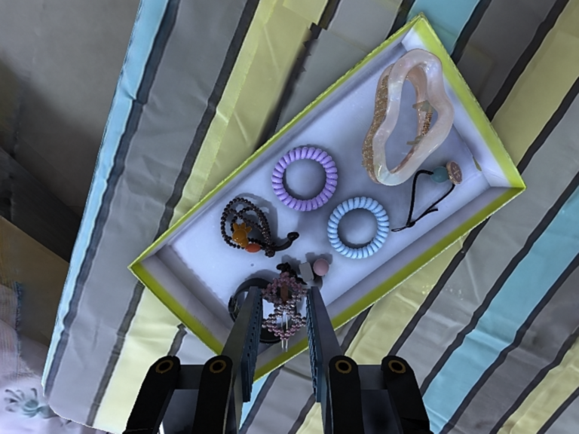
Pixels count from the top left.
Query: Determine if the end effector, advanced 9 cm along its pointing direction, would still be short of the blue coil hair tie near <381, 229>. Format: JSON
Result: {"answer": false}
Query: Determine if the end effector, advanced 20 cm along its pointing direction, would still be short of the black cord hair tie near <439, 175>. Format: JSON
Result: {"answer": false}
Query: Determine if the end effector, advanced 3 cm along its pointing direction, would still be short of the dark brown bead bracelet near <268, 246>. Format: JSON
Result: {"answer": true}
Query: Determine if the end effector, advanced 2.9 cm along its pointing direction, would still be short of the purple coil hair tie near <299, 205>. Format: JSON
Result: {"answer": true}
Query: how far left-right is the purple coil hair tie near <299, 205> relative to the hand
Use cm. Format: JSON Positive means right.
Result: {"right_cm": 1.2}
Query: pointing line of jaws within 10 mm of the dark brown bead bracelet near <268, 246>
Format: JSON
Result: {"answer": false}
